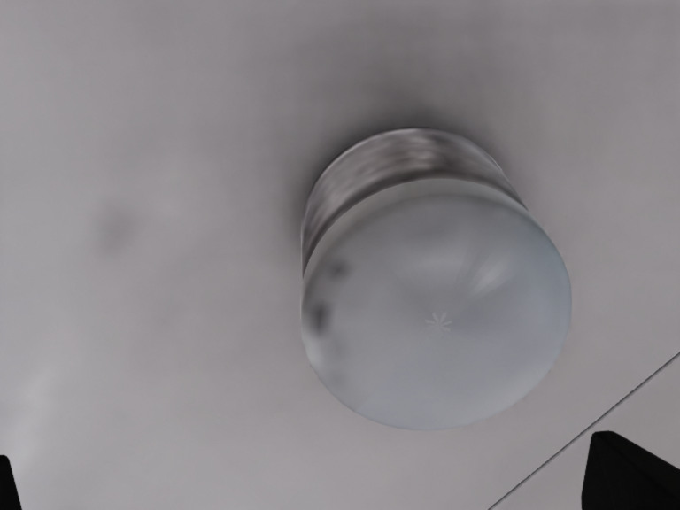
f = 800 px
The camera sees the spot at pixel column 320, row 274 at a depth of 0.170 meters.
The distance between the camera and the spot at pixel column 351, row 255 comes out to 0.168 meters.
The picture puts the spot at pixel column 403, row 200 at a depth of 0.165 meters.
